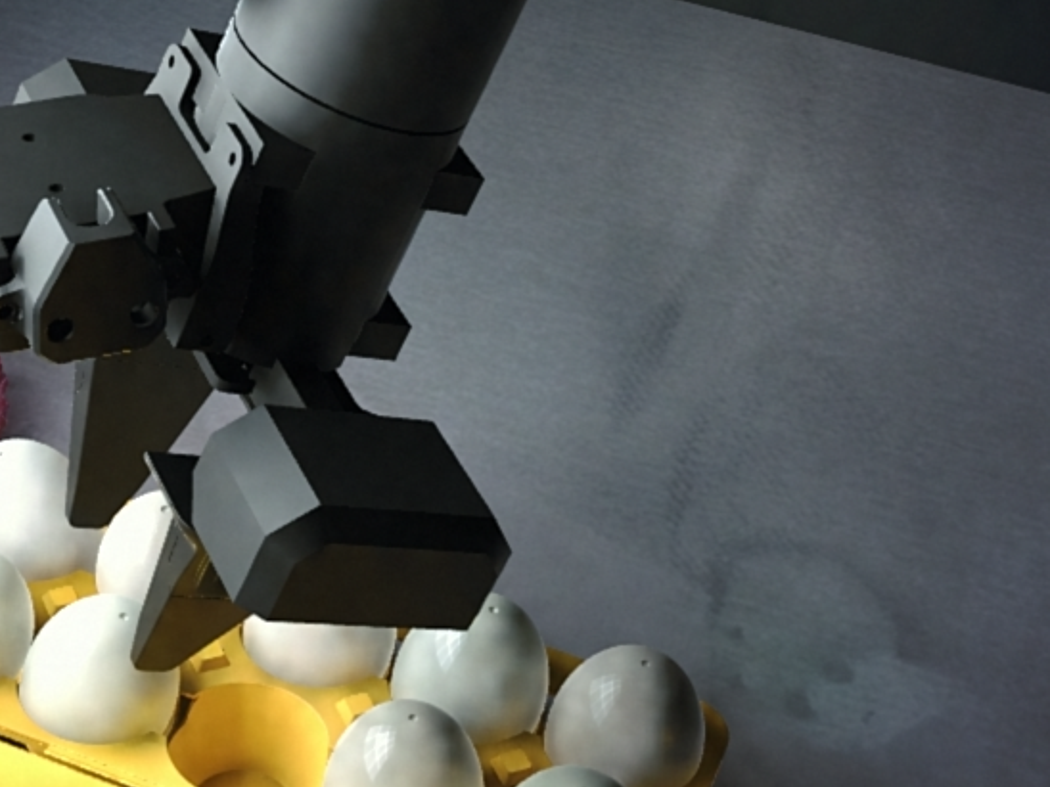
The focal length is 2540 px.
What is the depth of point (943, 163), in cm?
93.1
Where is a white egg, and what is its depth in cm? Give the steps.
Position in the image: (397, 772)
Edges: (324, 776), (482, 776)
Apparent span = 482 - 324 = 158 px
True span ~ 3.9 cm
Distance = focal length * true span / apparent span = 2540 * 3.9 / 158 = 62.7 cm
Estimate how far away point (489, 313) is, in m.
0.842
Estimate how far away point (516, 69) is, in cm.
96.0
